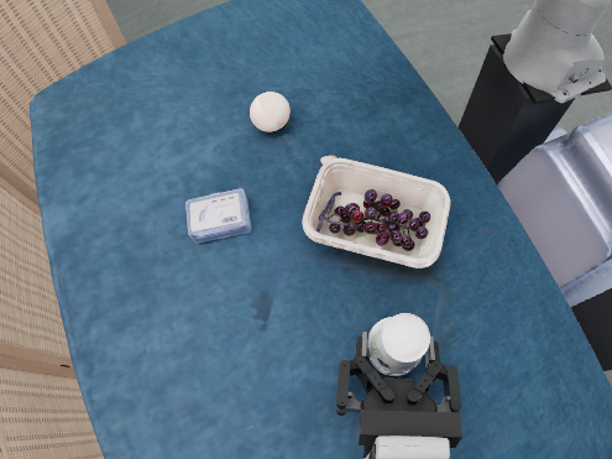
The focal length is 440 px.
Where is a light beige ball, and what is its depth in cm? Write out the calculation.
Location: (273, 111)
Edges: (255, 126), (284, 97)
Size in pixels = √((284 - 255)² + (126 - 97)²) = 41 px
Real size ≈ 6.0 cm
Distance from the camera = focal length × real size / size in pixels = 440 × 6.0 / 41 = 64.4 cm
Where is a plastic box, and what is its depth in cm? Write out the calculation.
Location: (225, 205)
Edges: (213, 194), (222, 238)
Size in pixels = √((222 - 213)² + (238 - 194)²) = 45 px
Real size ≈ 6.4 cm
Distance from the camera = focal length × real size / size in pixels = 440 × 6.4 / 45 = 62.6 cm
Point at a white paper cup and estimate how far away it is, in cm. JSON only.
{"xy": [398, 347], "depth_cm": 45.6}
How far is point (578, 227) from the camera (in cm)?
72.5
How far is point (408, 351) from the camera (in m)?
0.455
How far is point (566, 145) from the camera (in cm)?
71.4
